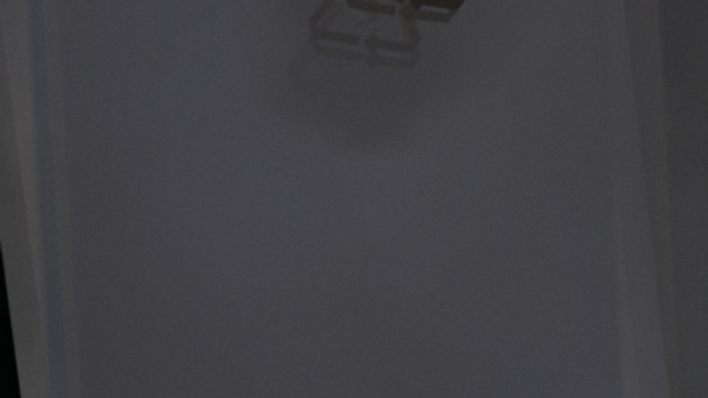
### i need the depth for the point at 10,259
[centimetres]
11.3 cm.

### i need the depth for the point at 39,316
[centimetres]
11.1 cm.

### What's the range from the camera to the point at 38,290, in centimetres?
11.1 cm.

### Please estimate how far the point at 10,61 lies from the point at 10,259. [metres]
0.037 m.

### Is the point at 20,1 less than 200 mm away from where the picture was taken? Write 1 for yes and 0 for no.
1

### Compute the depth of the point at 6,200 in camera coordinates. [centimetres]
11.2 cm.

